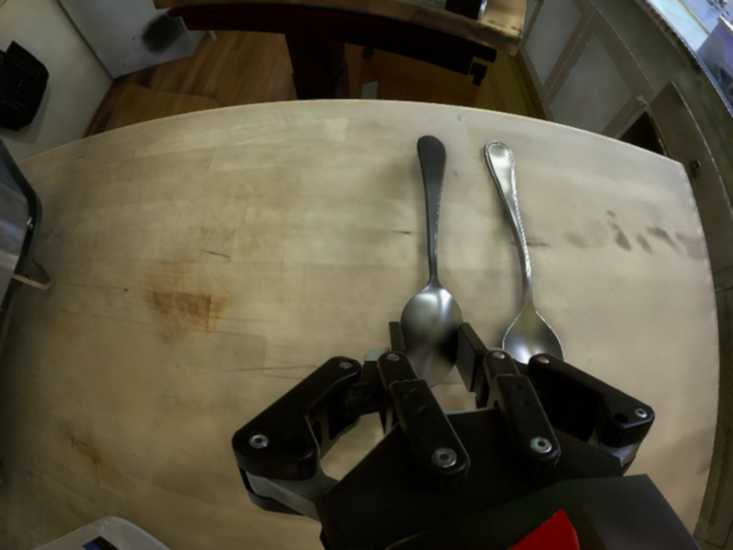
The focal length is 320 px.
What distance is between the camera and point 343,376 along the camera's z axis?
0.107 metres

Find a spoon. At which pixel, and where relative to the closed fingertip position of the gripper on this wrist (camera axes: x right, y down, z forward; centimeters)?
(432, 360), offset (0.0, 0.9, -1.5)

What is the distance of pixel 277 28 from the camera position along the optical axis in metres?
0.392

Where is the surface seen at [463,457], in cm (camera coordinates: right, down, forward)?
(2.2, 4.2, 6.4)

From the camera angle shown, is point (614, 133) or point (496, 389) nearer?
point (496, 389)

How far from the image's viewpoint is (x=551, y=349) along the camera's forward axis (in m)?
0.172

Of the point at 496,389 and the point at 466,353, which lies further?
the point at 466,353

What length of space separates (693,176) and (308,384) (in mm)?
856

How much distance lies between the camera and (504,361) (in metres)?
0.115

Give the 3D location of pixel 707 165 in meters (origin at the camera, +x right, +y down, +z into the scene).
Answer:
(0.729, -0.233, 0.380)

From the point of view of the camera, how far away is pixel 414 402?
86mm

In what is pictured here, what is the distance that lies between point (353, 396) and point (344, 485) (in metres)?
0.048

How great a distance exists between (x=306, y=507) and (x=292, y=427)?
23mm

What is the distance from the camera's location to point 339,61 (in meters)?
0.469

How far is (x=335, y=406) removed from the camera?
0.379 feet

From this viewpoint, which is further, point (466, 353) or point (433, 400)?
point (466, 353)

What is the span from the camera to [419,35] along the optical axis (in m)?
0.334

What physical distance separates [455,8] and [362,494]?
0.425 meters
